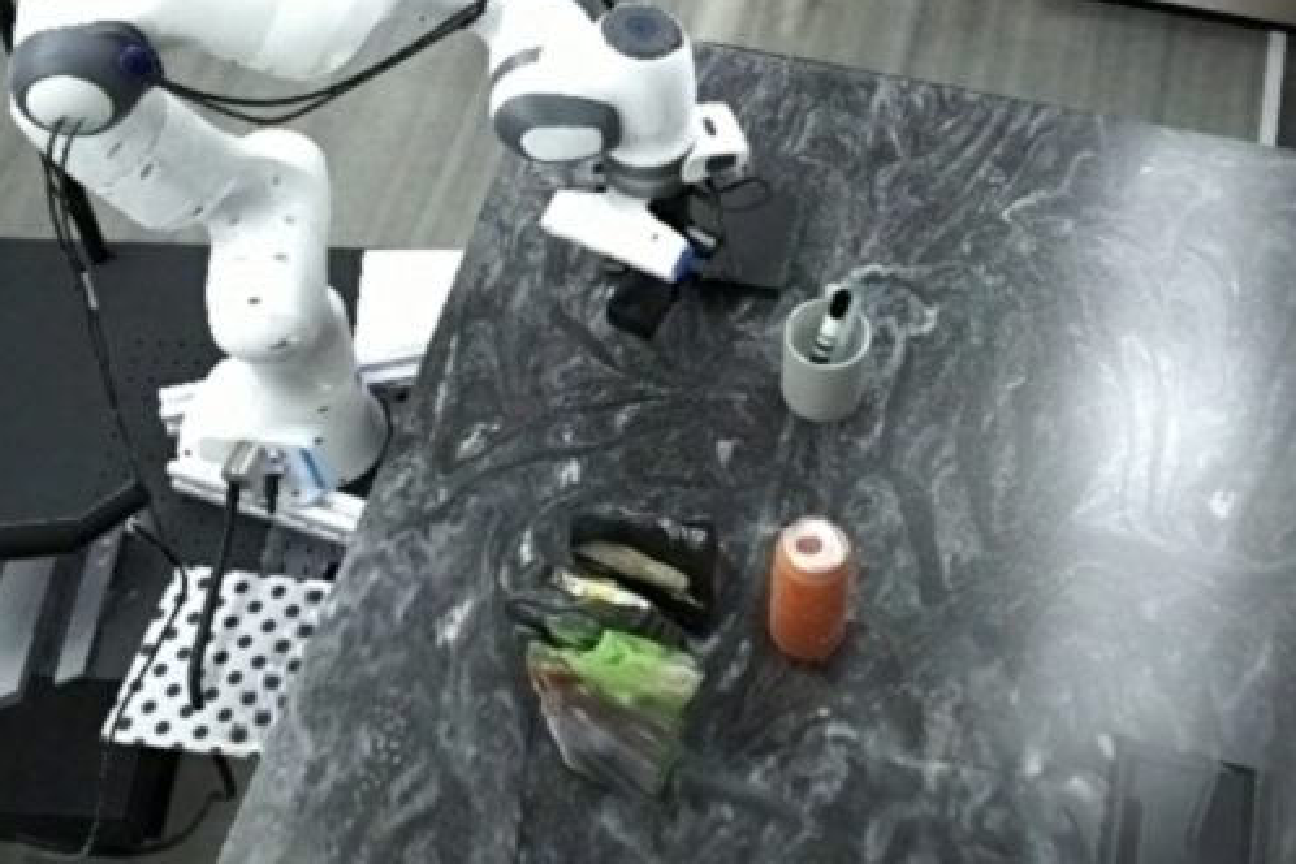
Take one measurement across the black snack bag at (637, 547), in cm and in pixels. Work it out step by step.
Real size ~ 15.2 cm
Edge pixels: (570, 525), (725, 577)
Apparent size = sqrt((725 - 570)**2 + (577 - 525)**2) = 163 px
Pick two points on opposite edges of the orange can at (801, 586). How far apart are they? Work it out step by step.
Real size ~ 6.4 cm
Edge pixels: (773, 584), (848, 591)
Apparent size = sqrt((848 - 773)**2 + (591 - 584)**2) = 75 px
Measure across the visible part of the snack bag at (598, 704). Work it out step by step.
Real size ~ 13.8 cm
Edge pixels: (533, 682), (684, 734)
Apparent size = sqrt((684 - 533)**2 + (734 - 682)**2) = 160 px
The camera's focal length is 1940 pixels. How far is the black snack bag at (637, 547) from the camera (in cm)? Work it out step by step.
Distance from the camera = focal length * real size / apparent size = 1940 * 15.2 / 163 = 180.9 cm
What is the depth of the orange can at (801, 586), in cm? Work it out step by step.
Distance from the camera = focal length * real size / apparent size = 1940 * 6.4 / 75 = 165.5 cm
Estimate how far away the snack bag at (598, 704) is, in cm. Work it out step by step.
Distance from the camera = focal length * real size / apparent size = 1940 * 13.8 / 160 = 167.3 cm
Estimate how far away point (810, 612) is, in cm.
165.8
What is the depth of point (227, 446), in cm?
204.9
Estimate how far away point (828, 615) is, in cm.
166.7
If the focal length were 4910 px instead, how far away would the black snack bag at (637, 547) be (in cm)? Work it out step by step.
Distance from the camera = focal length * real size / apparent size = 4910 * 15.2 / 163 = 457.9 cm
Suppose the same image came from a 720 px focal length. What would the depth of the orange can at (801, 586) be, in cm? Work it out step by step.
Distance from the camera = focal length * real size / apparent size = 720 * 6.4 / 75 = 61.4 cm
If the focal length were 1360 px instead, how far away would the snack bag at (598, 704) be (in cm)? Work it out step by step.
Distance from the camera = focal length * real size / apparent size = 1360 * 13.8 / 160 = 117.3 cm
